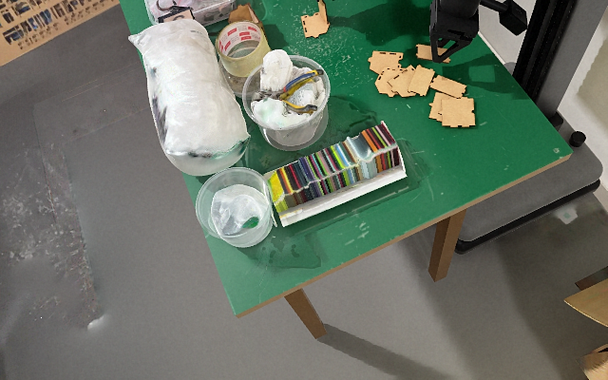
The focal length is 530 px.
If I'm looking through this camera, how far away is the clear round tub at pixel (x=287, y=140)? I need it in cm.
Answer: About 87.7 cm.
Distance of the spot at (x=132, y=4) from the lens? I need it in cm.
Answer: About 113.3 cm.
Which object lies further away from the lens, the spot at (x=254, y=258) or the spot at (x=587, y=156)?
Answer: The spot at (x=587, y=156).
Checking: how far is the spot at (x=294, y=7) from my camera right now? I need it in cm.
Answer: About 105.8 cm.
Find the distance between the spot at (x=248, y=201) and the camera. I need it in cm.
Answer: About 78.9 cm.
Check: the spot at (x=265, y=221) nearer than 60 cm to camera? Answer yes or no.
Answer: No.
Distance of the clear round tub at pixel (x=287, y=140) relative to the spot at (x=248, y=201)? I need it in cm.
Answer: About 14.5 cm.
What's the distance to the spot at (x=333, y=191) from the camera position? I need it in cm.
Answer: About 84.9 cm.
